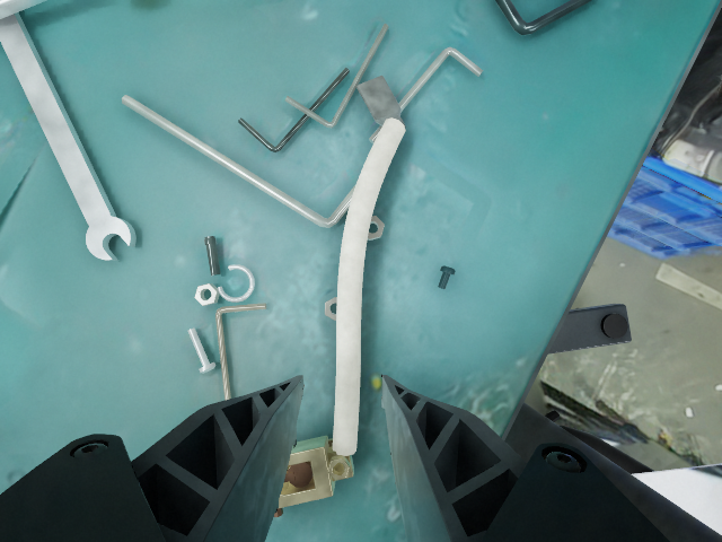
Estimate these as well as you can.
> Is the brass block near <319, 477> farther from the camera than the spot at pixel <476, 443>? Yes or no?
Yes
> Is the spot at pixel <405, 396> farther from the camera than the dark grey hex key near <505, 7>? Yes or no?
No
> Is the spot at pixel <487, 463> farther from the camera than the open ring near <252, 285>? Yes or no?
No
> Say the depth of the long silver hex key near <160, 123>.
Approximately 14.1 centimetres.
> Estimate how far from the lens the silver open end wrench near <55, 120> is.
Depth: 14.0 centimetres.
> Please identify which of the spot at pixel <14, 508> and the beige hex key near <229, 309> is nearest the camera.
Looks like the spot at pixel <14, 508>.
